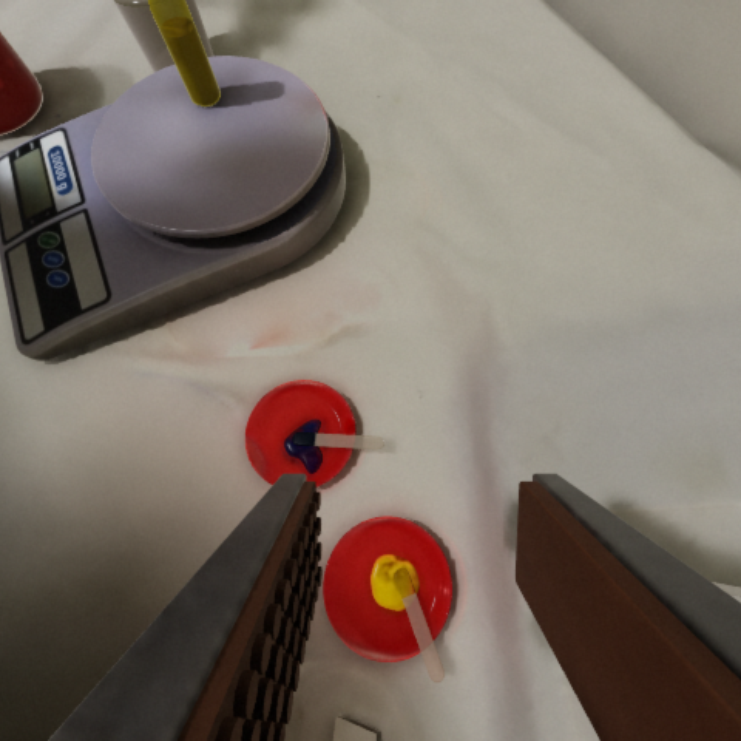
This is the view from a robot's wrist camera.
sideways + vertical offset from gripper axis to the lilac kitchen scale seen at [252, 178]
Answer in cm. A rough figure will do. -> Left by 8 centimetres; up by 12 centimetres
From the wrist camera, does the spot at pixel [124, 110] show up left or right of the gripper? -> Left
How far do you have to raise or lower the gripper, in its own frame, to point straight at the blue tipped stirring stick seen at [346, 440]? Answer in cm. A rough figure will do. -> Down by 2 centimetres
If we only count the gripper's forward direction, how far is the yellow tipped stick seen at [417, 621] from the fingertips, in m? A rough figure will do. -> 0.09 metres
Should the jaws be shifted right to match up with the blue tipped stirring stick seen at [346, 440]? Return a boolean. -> False
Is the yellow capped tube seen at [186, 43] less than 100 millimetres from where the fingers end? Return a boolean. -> False
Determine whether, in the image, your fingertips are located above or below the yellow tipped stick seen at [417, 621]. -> Above
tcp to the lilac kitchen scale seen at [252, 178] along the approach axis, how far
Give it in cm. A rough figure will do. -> 16 centimetres
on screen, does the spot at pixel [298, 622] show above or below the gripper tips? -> Below
